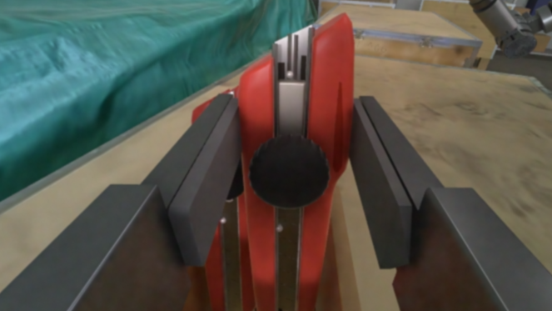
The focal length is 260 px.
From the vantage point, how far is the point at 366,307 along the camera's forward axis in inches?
7.24

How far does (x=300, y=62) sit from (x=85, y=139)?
48.4 centimetres

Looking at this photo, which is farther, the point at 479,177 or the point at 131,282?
the point at 479,177

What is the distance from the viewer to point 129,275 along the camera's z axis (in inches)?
1.29

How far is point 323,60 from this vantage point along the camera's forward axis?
0.06 metres

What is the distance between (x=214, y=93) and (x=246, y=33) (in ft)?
1.26

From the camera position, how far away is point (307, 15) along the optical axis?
114.6cm

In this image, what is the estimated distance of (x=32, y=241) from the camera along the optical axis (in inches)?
9.39

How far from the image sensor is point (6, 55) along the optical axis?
0.35 metres

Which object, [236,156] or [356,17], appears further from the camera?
[356,17]

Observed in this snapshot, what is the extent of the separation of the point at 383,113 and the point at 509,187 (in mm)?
314

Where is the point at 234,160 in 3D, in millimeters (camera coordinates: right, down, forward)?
(-10, 1, 67)

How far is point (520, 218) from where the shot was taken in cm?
23.4

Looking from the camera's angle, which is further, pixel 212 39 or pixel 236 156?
pixel 212 39

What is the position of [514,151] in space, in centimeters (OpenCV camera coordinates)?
(32.5, -0.7, 31.7)

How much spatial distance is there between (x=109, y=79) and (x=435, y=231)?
491mm

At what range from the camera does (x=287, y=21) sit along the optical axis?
3.145 feet

